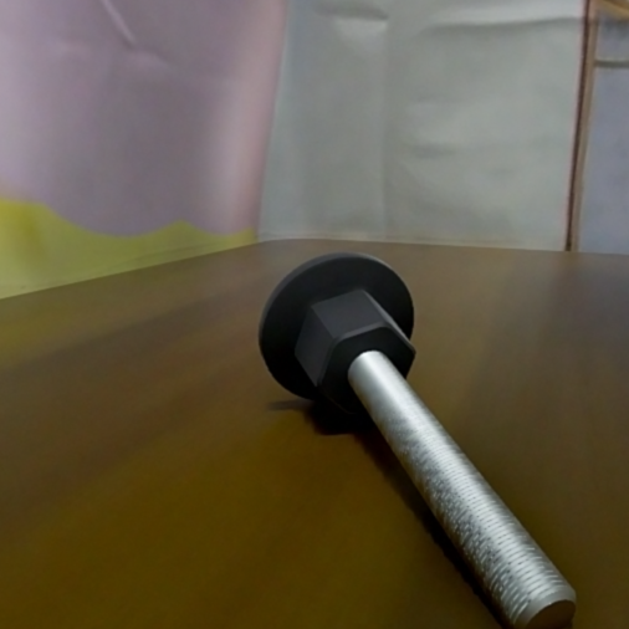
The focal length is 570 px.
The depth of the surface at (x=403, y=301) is 13.8 centimeters.
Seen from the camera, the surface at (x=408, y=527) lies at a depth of 9.2 centimeters.
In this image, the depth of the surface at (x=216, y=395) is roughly 15.0 centimeters.
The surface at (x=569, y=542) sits 8.7 centimeters from the camera.
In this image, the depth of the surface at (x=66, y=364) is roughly 17.7 centimeters.
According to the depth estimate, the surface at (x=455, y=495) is 8.3 centimeters from the camera.
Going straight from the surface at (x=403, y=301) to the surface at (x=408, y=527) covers 6.0 centimeters.
